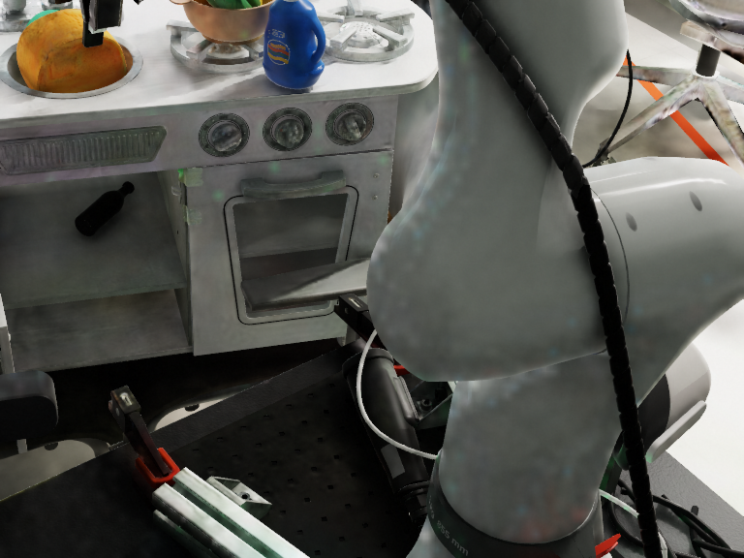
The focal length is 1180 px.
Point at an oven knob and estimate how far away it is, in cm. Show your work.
Pixel: (228, 133)
Edge pixels: (212, 137), (241, 137)
Span in the image = 241 - 212 = 29 px
Real span ≈ 3.3 cm
Distance from the camera = focal length · real span / span in the image = 1180 · 3.3 / 29 = 134.3 cm
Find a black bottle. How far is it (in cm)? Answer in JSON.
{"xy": [91, 218], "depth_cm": 152.8}
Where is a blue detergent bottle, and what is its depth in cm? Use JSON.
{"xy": [291, 66], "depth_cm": 132.3}
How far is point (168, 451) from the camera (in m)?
1.071
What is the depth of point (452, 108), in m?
0.665
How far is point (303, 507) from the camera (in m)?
1.022
